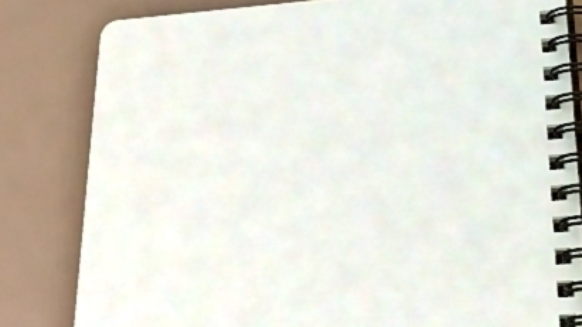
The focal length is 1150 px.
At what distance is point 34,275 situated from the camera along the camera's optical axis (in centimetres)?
34.3

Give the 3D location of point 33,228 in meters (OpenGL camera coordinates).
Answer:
(-0.075, -0.019, -0.347)

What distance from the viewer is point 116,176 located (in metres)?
0.34

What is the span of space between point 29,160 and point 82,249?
40 mm

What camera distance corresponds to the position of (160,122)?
337mm

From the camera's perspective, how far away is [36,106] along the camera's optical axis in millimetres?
360

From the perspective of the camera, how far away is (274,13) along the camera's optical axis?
33.7 cm

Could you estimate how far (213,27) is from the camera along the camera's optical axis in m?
0.34

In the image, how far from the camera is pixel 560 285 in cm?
29.5

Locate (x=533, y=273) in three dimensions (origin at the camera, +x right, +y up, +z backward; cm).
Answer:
(6.2, -2.8, -29.3)

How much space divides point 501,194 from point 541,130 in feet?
0.07

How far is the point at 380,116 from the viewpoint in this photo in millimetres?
317

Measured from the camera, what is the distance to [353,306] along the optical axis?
304mm

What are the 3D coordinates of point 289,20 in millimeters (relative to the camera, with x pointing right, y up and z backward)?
(0, 42, -334)
